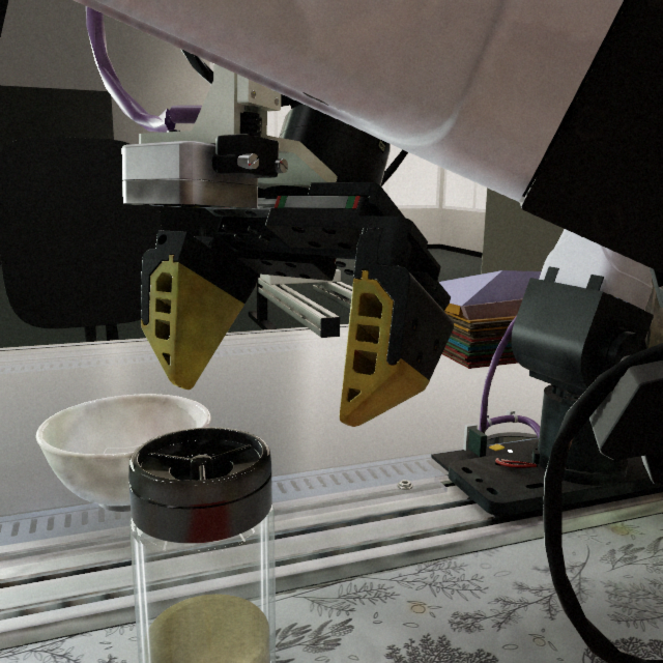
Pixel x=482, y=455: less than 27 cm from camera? No.
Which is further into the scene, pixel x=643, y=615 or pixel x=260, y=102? Farther: pixel x=643, y=615
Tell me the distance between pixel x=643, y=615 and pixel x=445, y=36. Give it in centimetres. Estimated: 35.5 cm.
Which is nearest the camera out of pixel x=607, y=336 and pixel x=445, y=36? Should be pixel x=445, y=36.
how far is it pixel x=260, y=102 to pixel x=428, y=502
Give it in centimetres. ~33.6 cm
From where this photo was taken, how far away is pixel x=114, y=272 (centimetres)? Roughly 195.6 cm from the viewpoint.
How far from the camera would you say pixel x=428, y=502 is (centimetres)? The depth is 47.6 cm.
